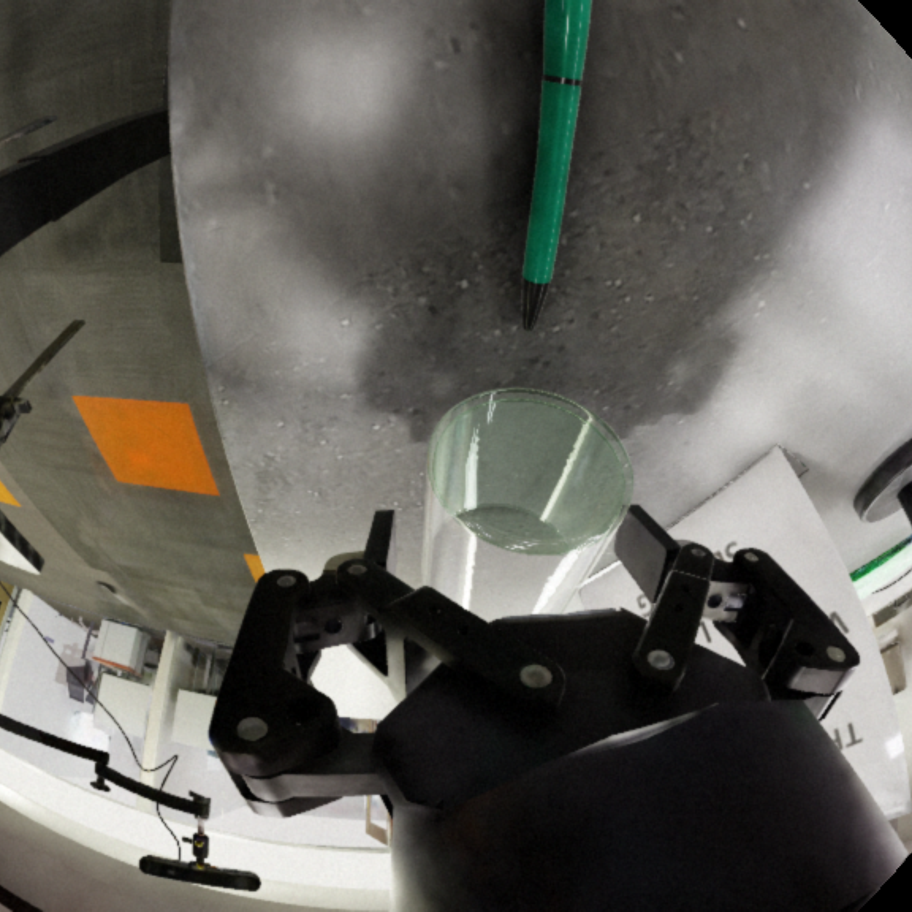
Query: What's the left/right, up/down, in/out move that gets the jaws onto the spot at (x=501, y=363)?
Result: The end effector reaches the spot at (x=501, y=363) with its fingertips after moving 2 mm left, 59 mm up and 17 mm forward.
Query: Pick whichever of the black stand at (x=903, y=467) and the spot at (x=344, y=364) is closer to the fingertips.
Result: Of the black stand and the spot at (x=344, y=364), the one the claw is nearest to is the spot at (x=344, y=364).
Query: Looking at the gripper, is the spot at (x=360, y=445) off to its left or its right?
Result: The spot at (x=360, y=445) is positioned to the gripper's left.
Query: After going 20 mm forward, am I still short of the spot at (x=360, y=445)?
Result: yep
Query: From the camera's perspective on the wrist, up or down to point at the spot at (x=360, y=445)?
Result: Going by the hand-eye camera, the hand must shift toward the spot at (x=360, y=445) up.
